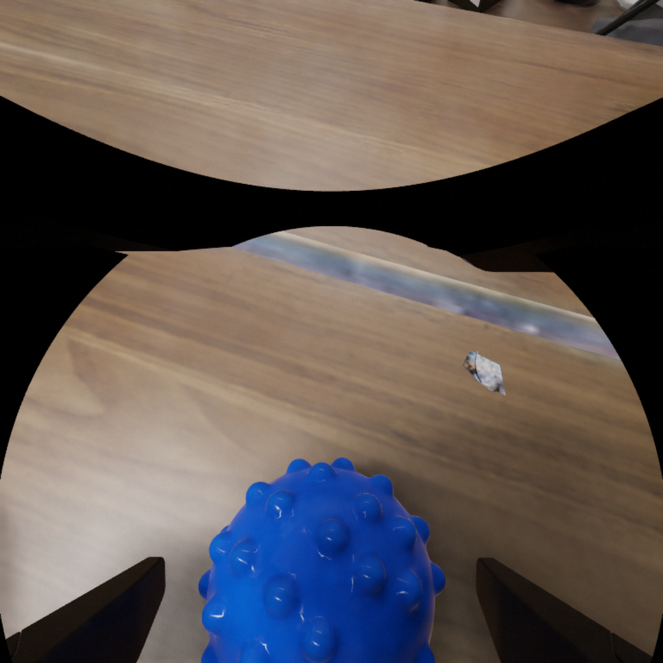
<question>Measure how far point (256, 76) is from the gripper's fingertips.
a. 43.6 cm b. 99.7 cm c. 66.0 cm d. 28.9 cm</question>
<answer>d</answer>
<question>From the TCP, which is closer: point (457, 579) or point (121, 98)?
a. point (457, 579) b. point (121, 98)</question>
<answer>a</answer>
